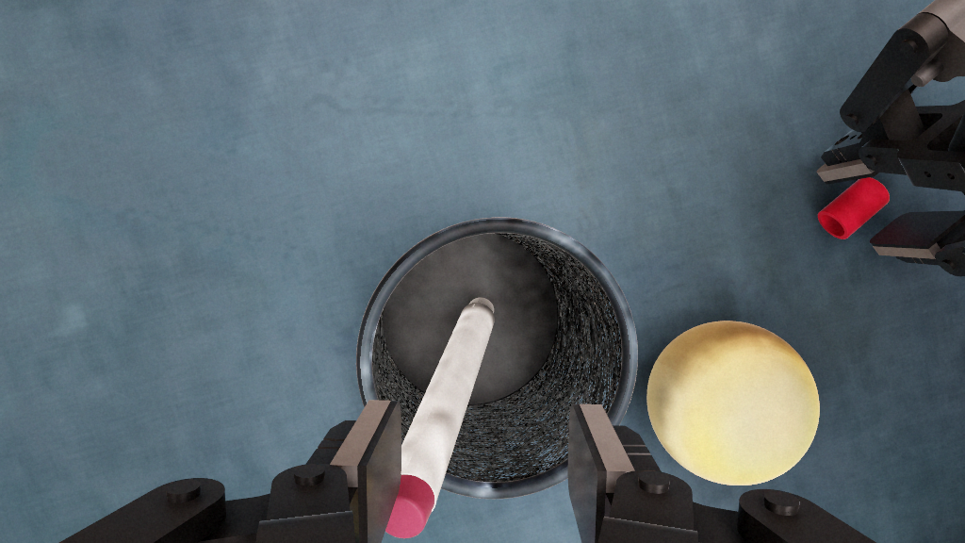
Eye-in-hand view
Question: Move the end effector until it points at the spot at (920,8) — how far in each direction, sideways and vertical? Reply in plain English.
Answer: Just 7.8 inches right and 5.4 inches up.

Question: How far is the yellow rounded disc in front of your fingers, counting only the direction they point? Reply in plain English.
Answer: I'd say 3.5 inches.

Question: For alignment with the yellow rounded disc, what lateral step should the arm take? Reply in plain English.
Answer: 3.4 inches right, more or less.

Question: what in-plane offset gets the end effector aligned with the spot at (226,316) in the wrist cam view
Reply in plain English.
Answer: The move is 4.4 inches left and 0.1 inches up.

Question: Tell me the horizontal and vertical moves to align the end effector with the spot at (494,304). Reply in plain English.
Answer: Adjust 0.1 inches right and 0.2 inches up.

Question: how much further forward from the fingertips to the spot at (494,304)
Reply in plain English.
Answer: 5.5 inches from the fingertips.

